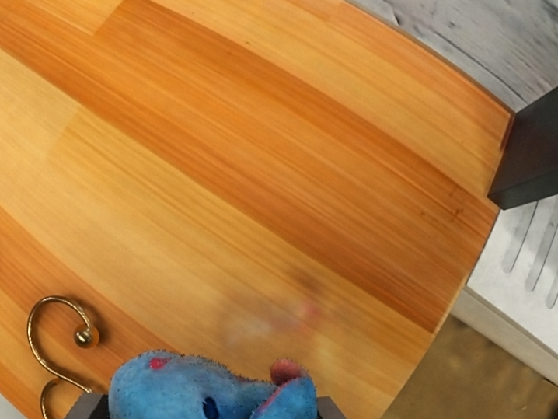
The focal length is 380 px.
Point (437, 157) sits 0.156 meters from the camera.
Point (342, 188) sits 0.151 meters from the camera.
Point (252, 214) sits 0.147 meters from the camera.
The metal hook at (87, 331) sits 0.127 meters from the camera.
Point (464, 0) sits 0.123 meters from the camera.
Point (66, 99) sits 0.145 meters from the camera.
